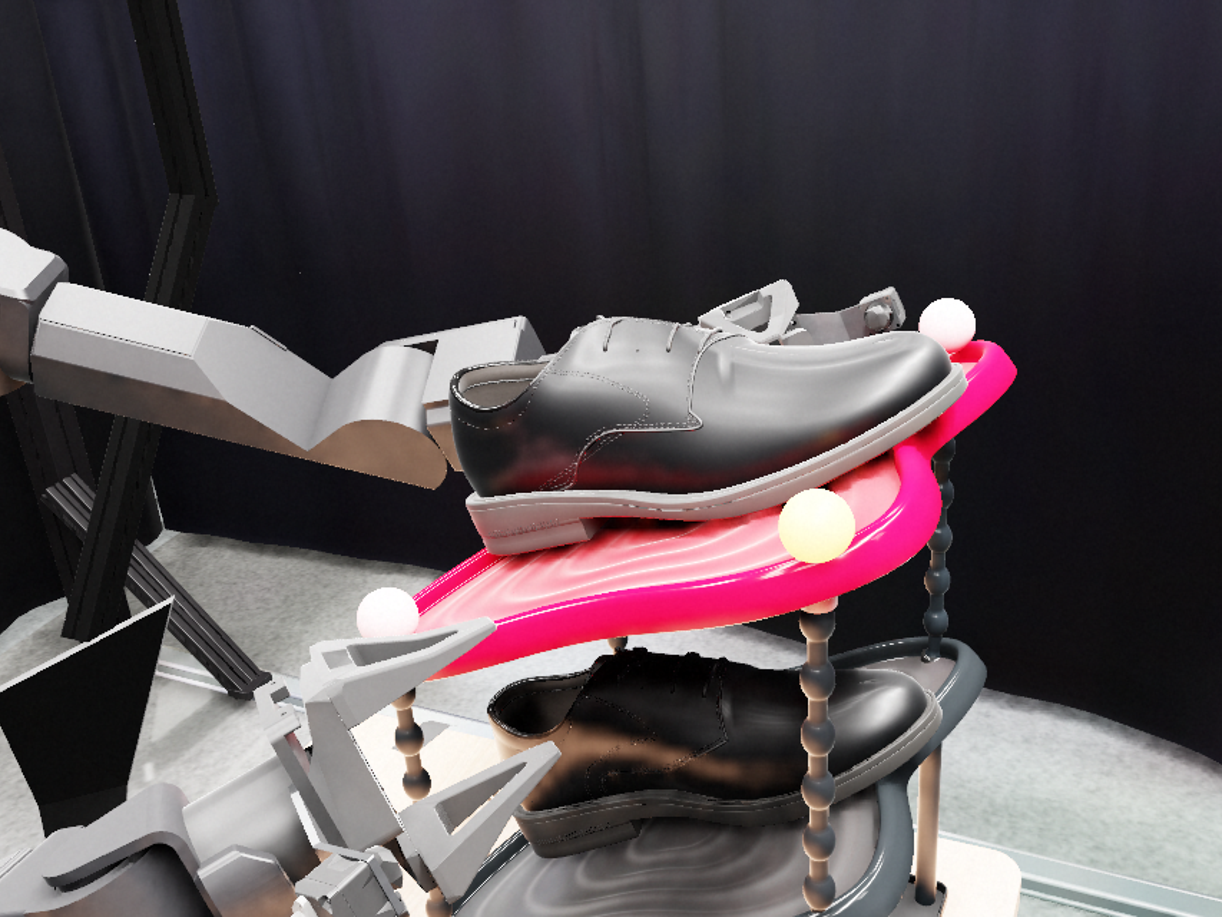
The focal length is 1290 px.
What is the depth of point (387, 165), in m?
2.298
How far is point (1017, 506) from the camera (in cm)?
202.6
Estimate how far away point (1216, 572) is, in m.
1.881
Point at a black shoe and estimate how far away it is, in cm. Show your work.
Location: (588, 430)
Opposite edges: (457, 451), (962, 366)
Size in pixels = √((962 − 457)² + (451 − 366)²) = 512 px
True size ≈ 27.1 cm
Distance from the camera = focal length × true size ÷ size in pixels = 1290 × 27.1 ÷ 512 = 68.3 cm
